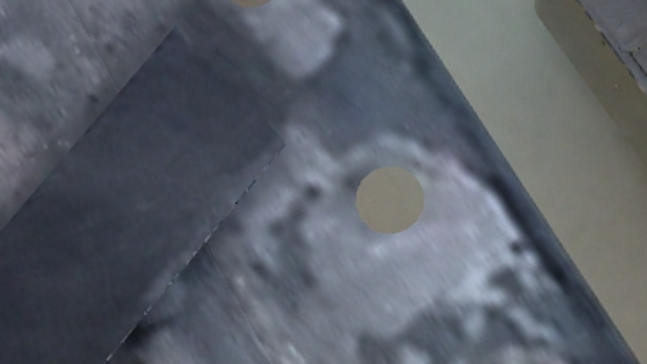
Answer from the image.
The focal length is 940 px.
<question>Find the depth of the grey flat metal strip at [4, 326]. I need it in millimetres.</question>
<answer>163 mm.</answer>
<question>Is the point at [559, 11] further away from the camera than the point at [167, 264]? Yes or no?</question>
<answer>Yes.</answer>
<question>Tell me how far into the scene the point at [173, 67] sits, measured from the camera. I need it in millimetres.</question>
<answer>175 mm.</answer>
